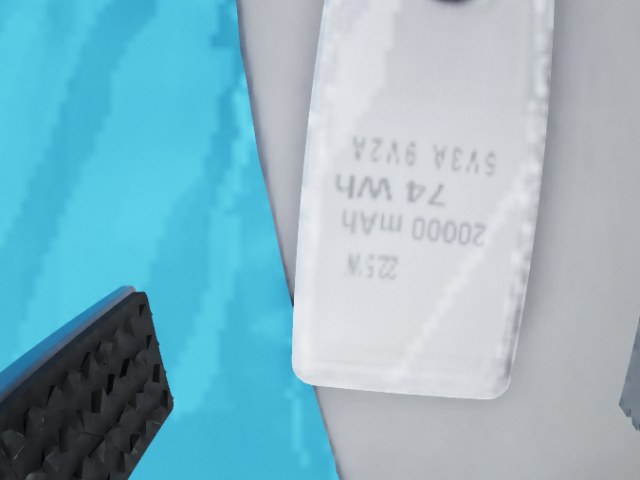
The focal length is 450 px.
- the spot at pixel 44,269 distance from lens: 169 mm
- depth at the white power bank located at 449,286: 122 mm
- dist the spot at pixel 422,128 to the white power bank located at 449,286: 45 mm
